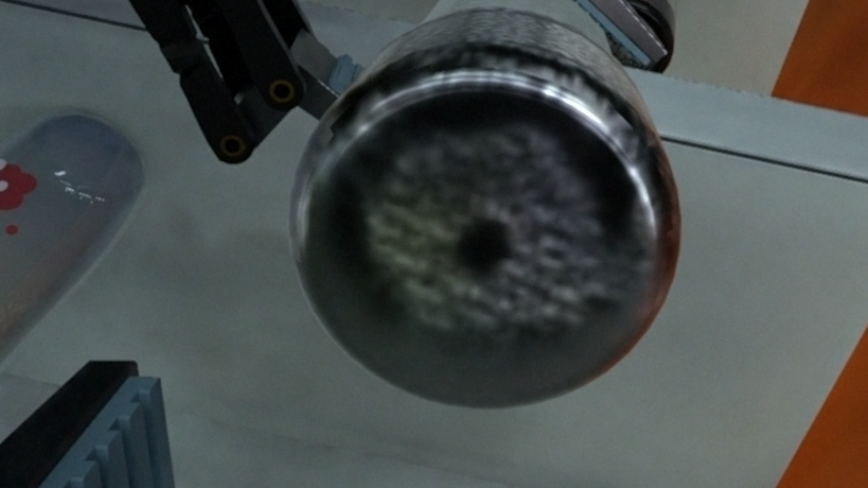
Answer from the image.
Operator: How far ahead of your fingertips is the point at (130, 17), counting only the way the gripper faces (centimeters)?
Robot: 31.8
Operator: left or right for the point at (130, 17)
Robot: left
